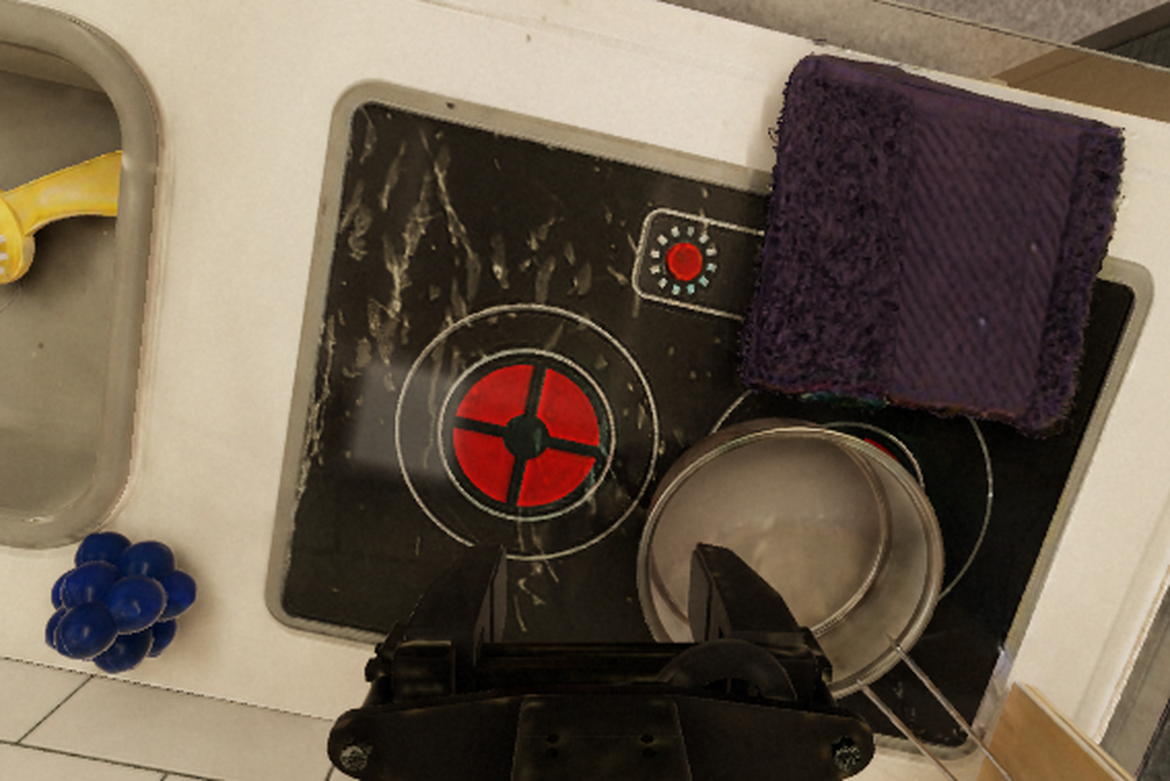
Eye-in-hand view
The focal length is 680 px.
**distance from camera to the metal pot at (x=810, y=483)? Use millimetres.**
About 238 millimeters

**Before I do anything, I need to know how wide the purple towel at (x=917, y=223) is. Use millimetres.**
About 106 millimeters

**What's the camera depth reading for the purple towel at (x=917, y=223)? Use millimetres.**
About 209 millimeters

